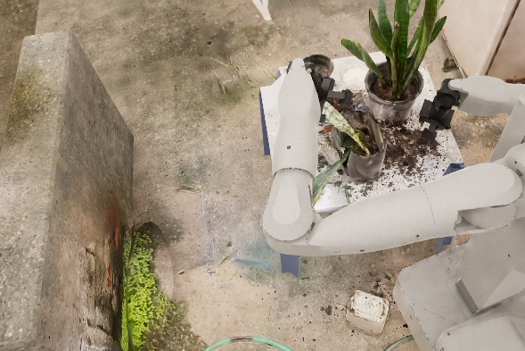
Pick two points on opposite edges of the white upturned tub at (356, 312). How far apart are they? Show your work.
Real size ≈ 15.2 cm
Edge pixels: (361, 328), (372, 293)
Size in the image = √((372 - 361)² + (328 - 293)²) = 37 px
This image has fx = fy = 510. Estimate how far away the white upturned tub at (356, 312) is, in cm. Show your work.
Distance from the camera = focal length · real size / size in the image = 510 · 15.2 / 37 = 209.5 cm
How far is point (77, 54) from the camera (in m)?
2.048
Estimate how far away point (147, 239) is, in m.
2.256
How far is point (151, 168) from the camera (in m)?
2.542
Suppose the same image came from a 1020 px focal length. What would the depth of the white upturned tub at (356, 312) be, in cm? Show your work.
Distance from the camera = focal length · real size / size in the image = 1020 · 15.2 / 37 = 419.0 cm
